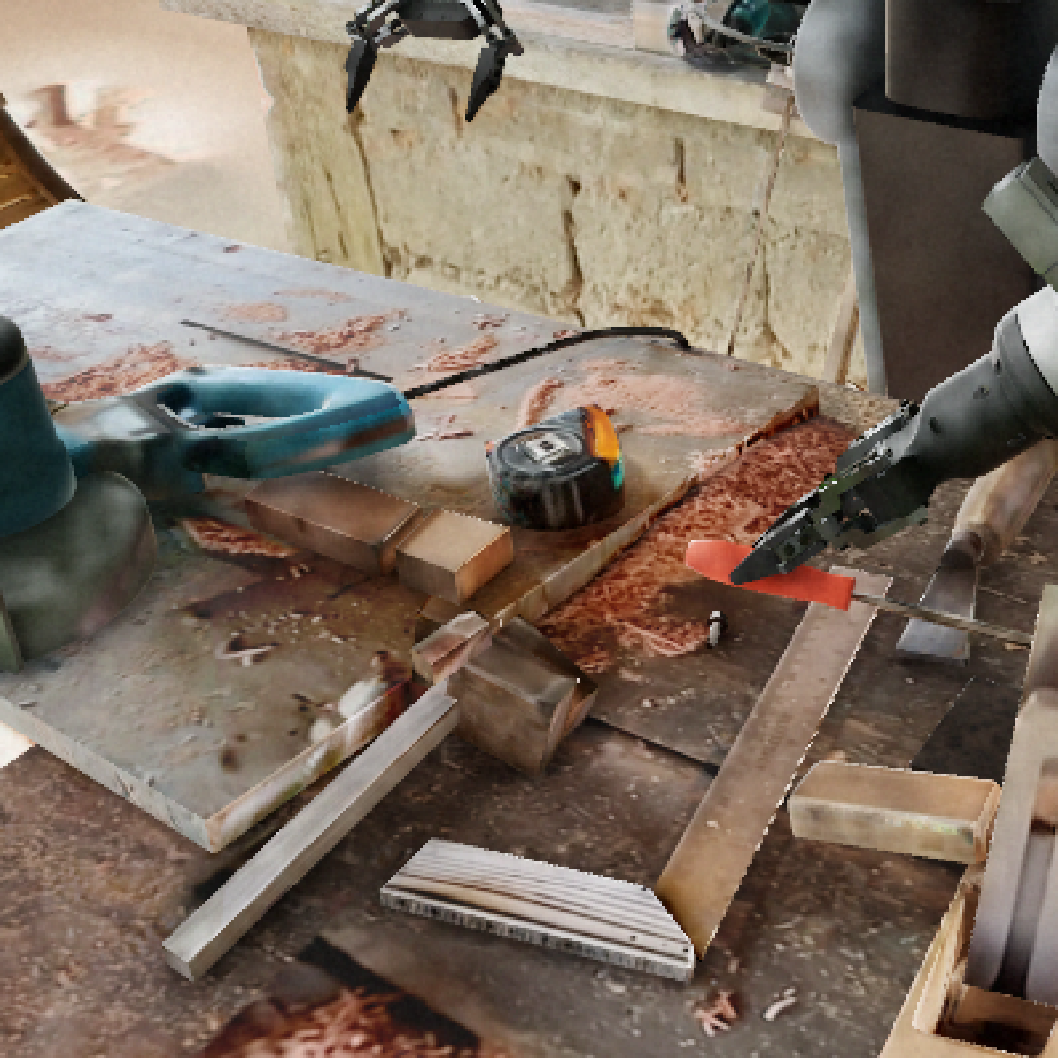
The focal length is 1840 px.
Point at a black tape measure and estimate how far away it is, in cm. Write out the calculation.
Pixel: (570, 471)
Edges: (492, 496), (621, 453)
Size in pixels = √((621 − 492)² + (496 − 453)²) = 136 px
Physical size ≈ 8.4 cm
Depth = focal length × physical size / size in pixels = 1840 × 8.4 / 136 = 113.6 cm
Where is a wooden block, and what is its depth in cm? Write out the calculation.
Pixel: (434, 562)
Edges: (399, 544), (505, 570)
Size in pixels = √((505 − 399)² + (570 − 544)²) = 109 px
Physical size ≈ 6.3 cm
Depth = focal length × physical size / size in pixels = 1840 × 6.3 / 109 = 106.3 cm
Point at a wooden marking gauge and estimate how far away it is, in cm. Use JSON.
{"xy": [525, 700], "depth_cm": 91.5}
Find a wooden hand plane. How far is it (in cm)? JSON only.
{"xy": [1048, 859], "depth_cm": 78.3}
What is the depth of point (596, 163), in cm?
278.2
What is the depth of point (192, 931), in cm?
84.0
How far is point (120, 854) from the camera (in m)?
0.917
